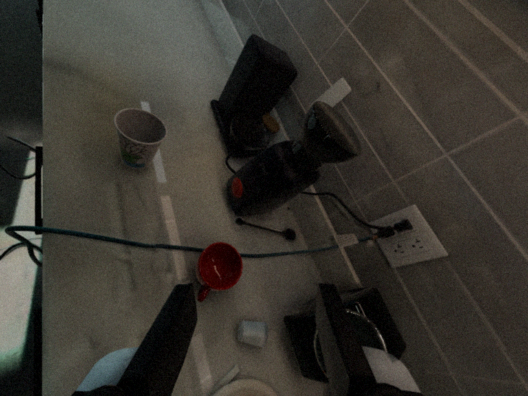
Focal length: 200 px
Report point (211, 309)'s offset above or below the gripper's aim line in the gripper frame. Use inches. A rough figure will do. down by 11
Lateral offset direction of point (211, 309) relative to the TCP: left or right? left
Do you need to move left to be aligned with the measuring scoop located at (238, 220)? yes
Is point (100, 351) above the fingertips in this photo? no
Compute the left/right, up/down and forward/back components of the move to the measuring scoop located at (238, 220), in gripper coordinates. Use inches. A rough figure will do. left by 2, then down by 6, then forward by 16
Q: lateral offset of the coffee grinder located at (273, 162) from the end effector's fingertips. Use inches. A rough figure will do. right by 1
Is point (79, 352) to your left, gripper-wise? yes
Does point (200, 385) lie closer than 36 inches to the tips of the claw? yes
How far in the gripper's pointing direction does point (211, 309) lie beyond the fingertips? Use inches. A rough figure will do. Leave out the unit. 10
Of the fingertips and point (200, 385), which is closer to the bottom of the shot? point (200, 385)
